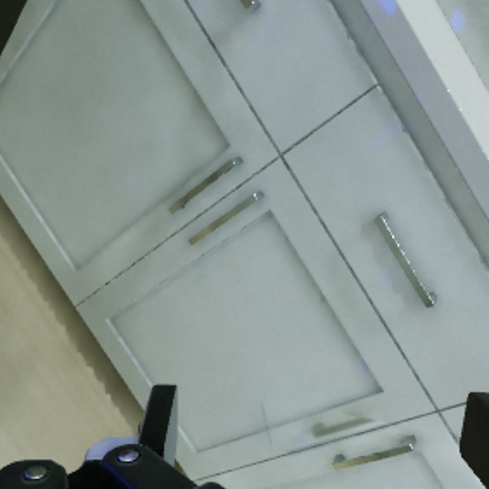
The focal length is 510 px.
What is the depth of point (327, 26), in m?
0.69
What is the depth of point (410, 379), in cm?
82.7
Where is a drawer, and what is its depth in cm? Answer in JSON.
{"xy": [465, 349], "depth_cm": 76.7}
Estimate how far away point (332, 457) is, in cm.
95.9
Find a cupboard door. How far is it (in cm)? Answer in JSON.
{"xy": [228, 296], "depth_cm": 94.4}
